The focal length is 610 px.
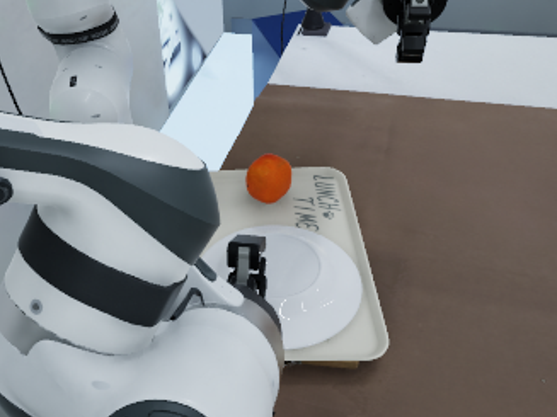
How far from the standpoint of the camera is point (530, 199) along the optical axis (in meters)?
1.015

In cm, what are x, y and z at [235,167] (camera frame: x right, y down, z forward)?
(-7.6, -7.2, 107.8)

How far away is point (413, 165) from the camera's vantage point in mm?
1083

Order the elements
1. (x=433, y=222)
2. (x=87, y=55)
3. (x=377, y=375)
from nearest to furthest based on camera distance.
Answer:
1. (x=377, y=375)
2. (x=87, y=55)
3. (x=433, y=222)

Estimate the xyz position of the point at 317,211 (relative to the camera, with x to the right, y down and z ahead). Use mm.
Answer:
(57, 5, 955)

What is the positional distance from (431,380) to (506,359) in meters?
0.096

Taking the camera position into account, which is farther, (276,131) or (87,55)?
(276,131)

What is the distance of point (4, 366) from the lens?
0.313 meters

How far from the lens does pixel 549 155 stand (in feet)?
3.625

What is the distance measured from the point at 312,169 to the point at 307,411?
1.389 feet

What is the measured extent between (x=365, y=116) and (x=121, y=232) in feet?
3.134

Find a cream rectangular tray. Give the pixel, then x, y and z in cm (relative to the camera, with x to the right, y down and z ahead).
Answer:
(327,196), at (7.4, -1.9, 98.3)

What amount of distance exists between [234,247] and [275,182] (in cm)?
41.6

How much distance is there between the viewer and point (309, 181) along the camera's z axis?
1013 millimetres

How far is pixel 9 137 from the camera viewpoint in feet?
0.855

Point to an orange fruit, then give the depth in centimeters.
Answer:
(268, 174), 92.0 centimeters

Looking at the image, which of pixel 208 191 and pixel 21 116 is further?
pixel 208 191

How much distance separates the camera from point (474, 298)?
0.857m

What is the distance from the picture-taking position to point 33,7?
2.471ft
